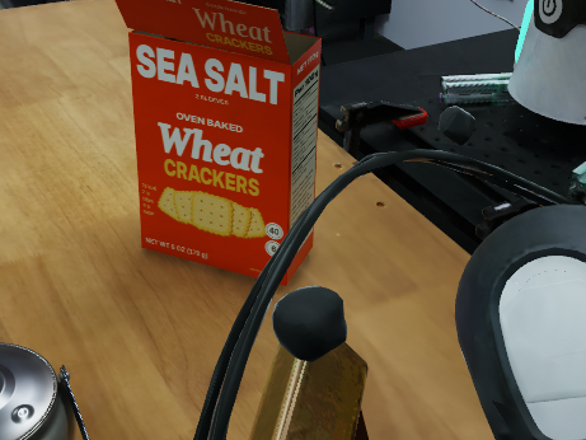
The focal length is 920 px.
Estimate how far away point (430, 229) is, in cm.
84.8
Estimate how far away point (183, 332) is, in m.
0.700
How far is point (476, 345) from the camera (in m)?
0.359
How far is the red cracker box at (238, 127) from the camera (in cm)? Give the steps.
Actual size ≈ 14.5 cm
Edges: (134, 123), (317, 131)
Apparent size = sqrt((317 - 134)^2 + (131 - 123)^2) = 183 px
Distance from the camera = focal length * actual size / apparent size = 920 * 14.5 / 183 = 72.9 cm
